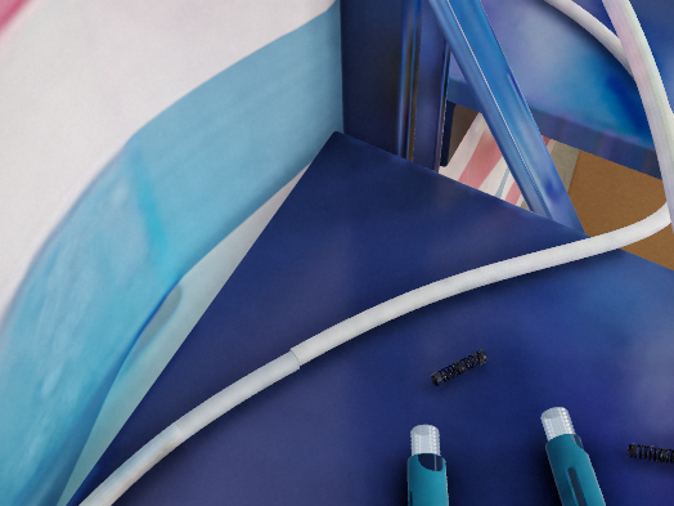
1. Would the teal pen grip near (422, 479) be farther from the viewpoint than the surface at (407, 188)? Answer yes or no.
no
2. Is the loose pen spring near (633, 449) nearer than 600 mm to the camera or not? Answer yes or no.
yes
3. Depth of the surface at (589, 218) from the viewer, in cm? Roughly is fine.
111 cm or so.
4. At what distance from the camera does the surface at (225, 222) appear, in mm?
Approximately 303 mm.
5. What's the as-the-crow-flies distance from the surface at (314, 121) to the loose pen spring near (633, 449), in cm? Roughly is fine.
Around 17 cm.
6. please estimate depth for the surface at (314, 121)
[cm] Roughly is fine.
Somewhere near 32 cm.
